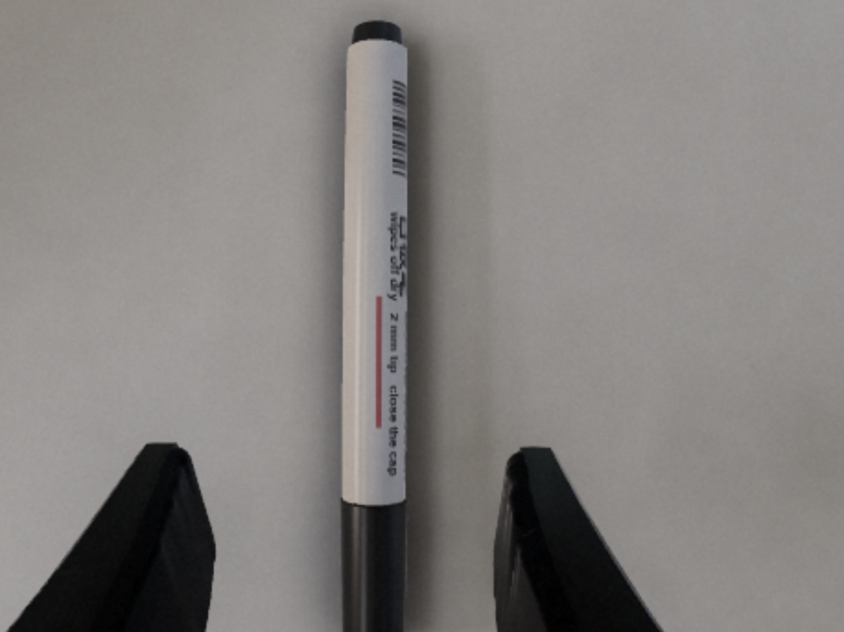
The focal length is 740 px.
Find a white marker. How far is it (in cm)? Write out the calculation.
Position in the image: (367, 229)
Endpoints: (375, 20), (375, 504)
Apparent size = 504 - 20 = 484 px
Actual size ≈ 10.1 cm
Distance from the camera = focal length · actual size / apparent size = 740 · 10.1 / 484 = 15.4 cm
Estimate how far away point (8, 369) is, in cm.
16.1
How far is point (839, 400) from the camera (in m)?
0.16
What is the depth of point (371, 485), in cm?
14.8
